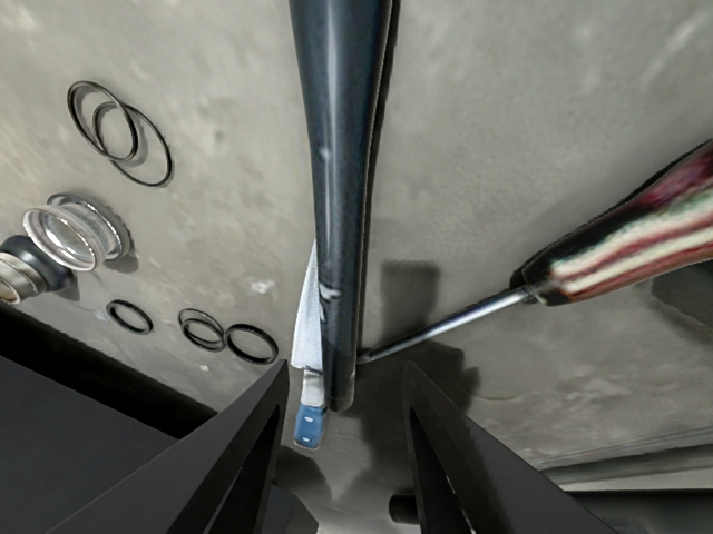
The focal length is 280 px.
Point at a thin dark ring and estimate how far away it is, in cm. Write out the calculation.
Pixel: (248, 328)
Edges: (225, 331), (276, 357)
Apparent size = √((276 - 225)² + (357 - 331)²) = 57 px
Actual size ≈ 4.2 cm
Depth = focal length · actual size / apparent size = 280 · 4.2 / 57 = 20.6 cm
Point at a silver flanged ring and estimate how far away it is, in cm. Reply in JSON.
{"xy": [38, 220], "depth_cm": 16.2}
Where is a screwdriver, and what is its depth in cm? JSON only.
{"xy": [667, 224], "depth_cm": 8.7}
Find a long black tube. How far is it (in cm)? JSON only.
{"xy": [341, 81], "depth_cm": 8.1}
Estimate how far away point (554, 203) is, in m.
0.113
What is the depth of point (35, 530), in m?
0.182
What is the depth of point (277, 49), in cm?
10.3
